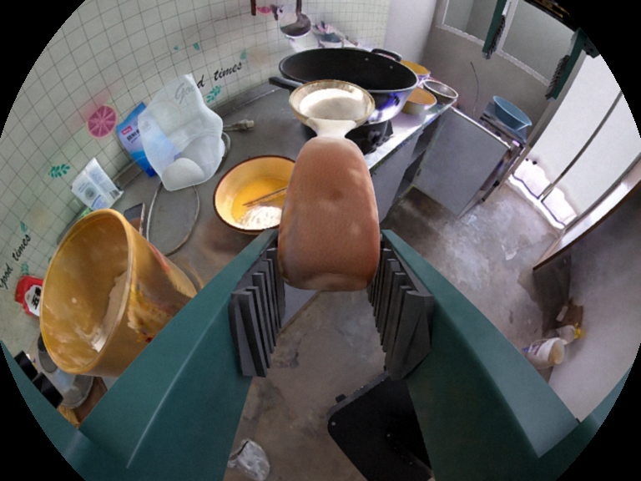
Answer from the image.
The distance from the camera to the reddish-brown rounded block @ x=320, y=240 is 5.8 cm.
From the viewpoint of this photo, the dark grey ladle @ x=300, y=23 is 54.2 cm away.
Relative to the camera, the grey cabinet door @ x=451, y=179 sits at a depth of 116.6 cm.
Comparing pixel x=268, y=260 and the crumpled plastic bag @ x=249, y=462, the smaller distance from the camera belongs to pixel x=268, y=260.
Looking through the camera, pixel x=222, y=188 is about 42.5 cm away.
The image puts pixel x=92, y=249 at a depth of 27.1 cm.
